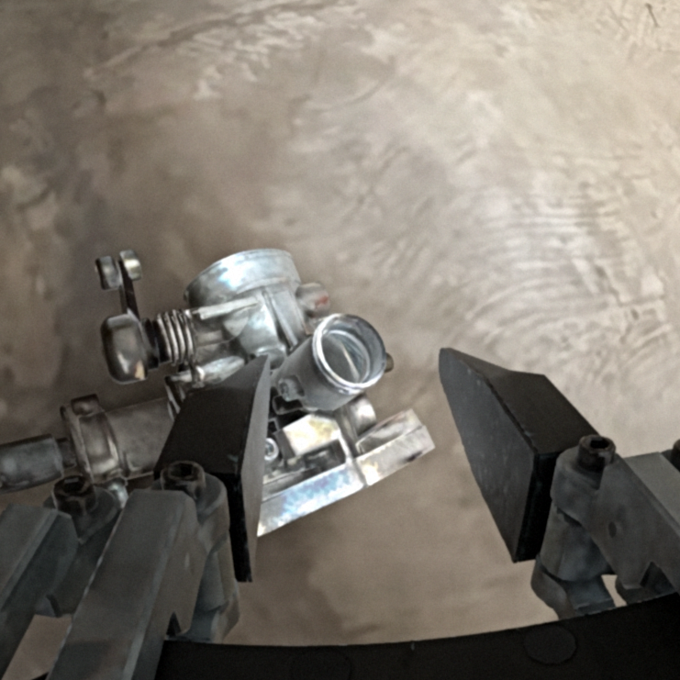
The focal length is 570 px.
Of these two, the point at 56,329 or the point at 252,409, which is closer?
the point at 252,409

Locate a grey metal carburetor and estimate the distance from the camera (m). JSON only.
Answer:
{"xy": [307, 458], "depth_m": 0.146}

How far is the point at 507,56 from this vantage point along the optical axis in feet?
0.931

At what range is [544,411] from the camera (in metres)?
0.087

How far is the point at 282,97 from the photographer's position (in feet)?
0.815

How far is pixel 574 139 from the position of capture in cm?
27.6

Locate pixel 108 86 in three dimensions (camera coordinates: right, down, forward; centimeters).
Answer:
(-10.8, -11.6, 23.3)

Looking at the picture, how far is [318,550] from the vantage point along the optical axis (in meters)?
0.203

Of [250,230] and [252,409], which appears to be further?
[250,230]

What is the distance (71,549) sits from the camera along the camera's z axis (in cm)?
5.3

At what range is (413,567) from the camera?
8.16 inches

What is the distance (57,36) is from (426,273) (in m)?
0.217

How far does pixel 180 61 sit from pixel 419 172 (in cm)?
12.7

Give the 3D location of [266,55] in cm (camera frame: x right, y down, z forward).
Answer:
(-3.5, -13.8, 25.3)

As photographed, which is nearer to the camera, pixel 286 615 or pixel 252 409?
pixel 252 409

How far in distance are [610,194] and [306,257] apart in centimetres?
16.6

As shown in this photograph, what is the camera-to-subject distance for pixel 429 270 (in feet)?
0.786

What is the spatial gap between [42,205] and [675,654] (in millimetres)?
246
